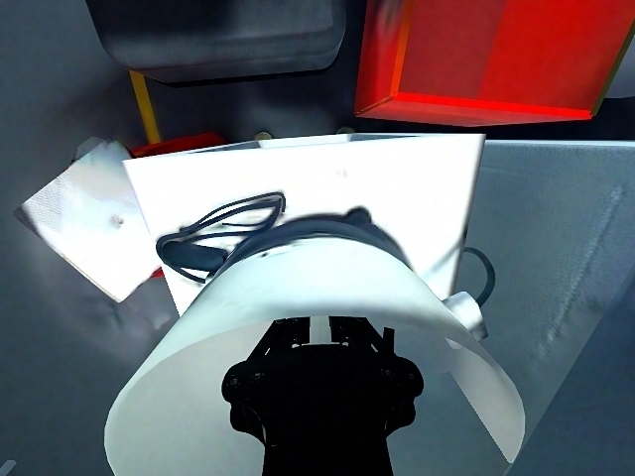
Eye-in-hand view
| depth to the spot at pixel 338,193 | 24 cm |
| the spot at pixel 386,305 camera depth | 12 cm |
| viewer distance to the white stand at 431,208 | 25 cm |
